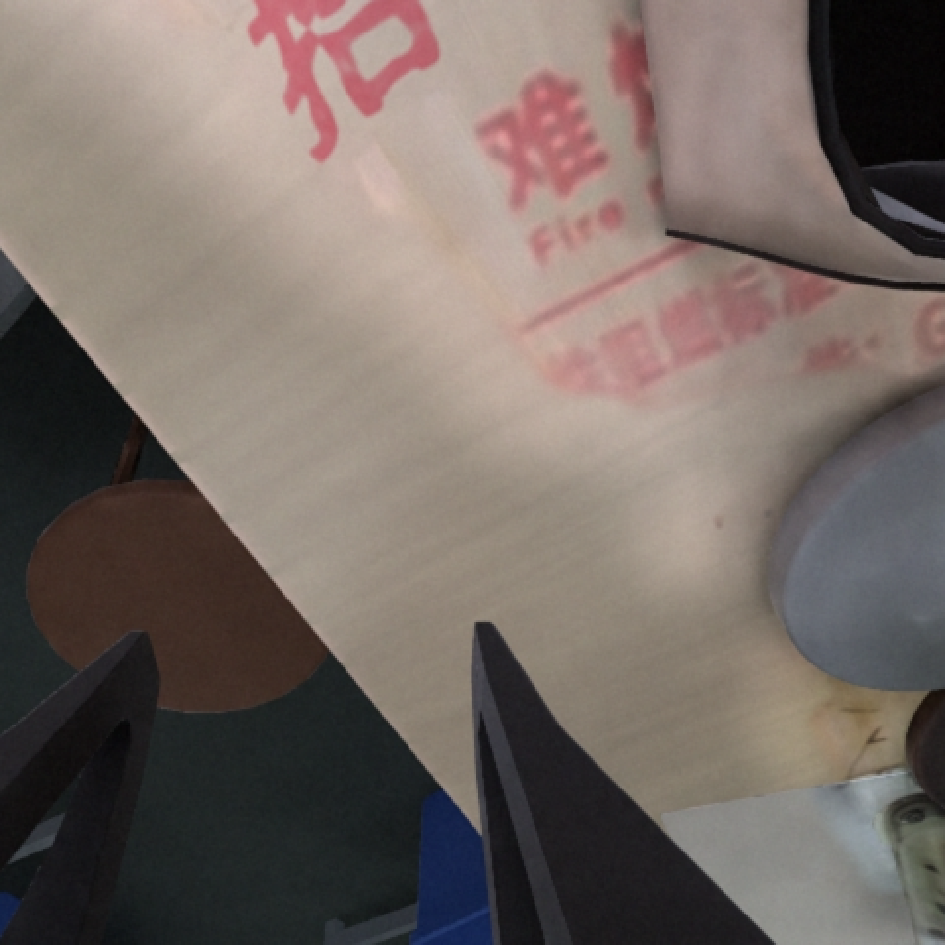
Looking down the gripper's axis, the fingertips are behind the spot at pixel (818, 266) by 11.3cm.
The horizontal offset in the image from the tool tip to the spot at pixel (818, 266) is 13.4cm right.
With the gripper as reference, the spot at pixel (936, 168) sits to the right.
Along where the gripper points, the separation between its tips and the spot at pixel (936, 168) is 13.2cm.
